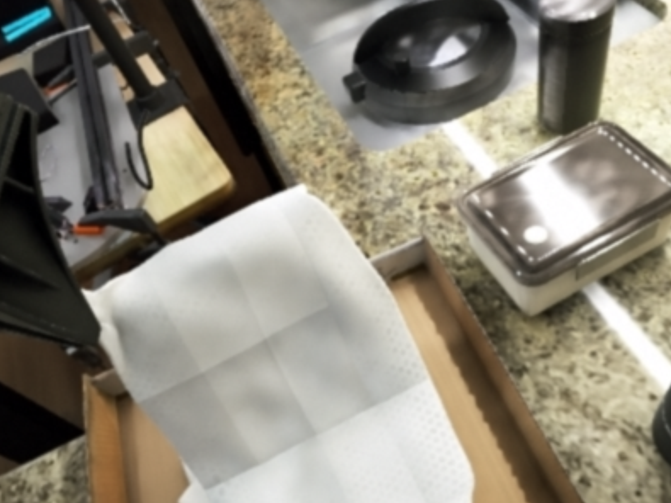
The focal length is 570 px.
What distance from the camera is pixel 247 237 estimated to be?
1.216ft

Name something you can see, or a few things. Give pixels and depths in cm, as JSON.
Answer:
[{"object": "food container", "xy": [569, 213], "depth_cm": 45.2}, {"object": "white towel", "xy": [306, 500], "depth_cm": 37.8}, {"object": "black can", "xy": [564, 19], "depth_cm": 51.1}]

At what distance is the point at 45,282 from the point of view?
12.09 inches

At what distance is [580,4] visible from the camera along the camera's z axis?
1.692 ft

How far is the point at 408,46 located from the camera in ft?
3.015

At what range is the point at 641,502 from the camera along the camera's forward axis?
36.3cm

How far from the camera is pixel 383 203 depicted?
612 millimetres

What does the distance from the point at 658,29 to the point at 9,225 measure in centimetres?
69.2

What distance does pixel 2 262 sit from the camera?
0.284m

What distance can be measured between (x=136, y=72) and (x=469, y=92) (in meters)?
0.480

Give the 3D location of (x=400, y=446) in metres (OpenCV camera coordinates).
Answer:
(0.046, 0.135, 0.380)

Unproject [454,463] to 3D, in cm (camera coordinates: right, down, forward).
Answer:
(8.1, 14.2, 36.3)

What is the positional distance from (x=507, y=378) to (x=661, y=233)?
0.194m

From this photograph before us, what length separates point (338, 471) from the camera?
38.0 cm
